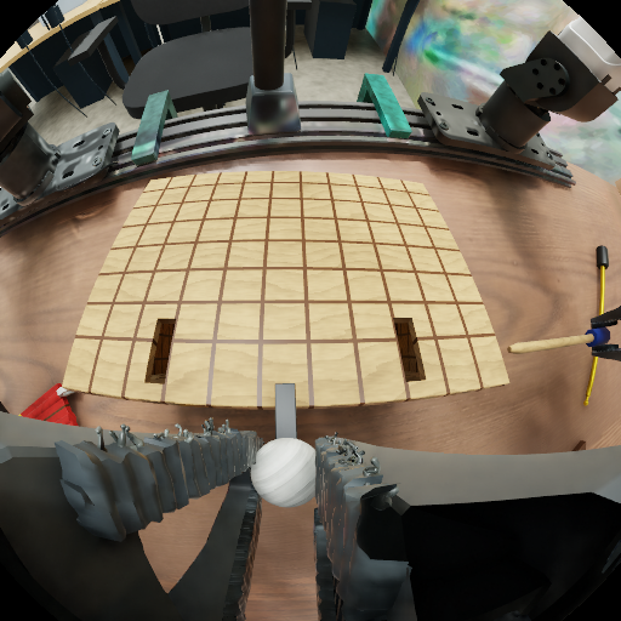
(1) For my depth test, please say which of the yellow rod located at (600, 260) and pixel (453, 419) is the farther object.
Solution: the yellow rod located at (600, 260)
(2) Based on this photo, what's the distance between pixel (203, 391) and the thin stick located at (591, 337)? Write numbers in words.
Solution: two hundred seventy-two millimetres
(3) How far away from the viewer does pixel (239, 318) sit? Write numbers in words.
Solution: ninety-five millimetres
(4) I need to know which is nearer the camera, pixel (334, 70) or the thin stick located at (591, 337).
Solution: the thin stick located at (591, 337)
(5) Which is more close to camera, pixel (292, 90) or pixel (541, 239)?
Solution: pixel (292, 90)
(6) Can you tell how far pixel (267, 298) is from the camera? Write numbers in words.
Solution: one hundred millimetres
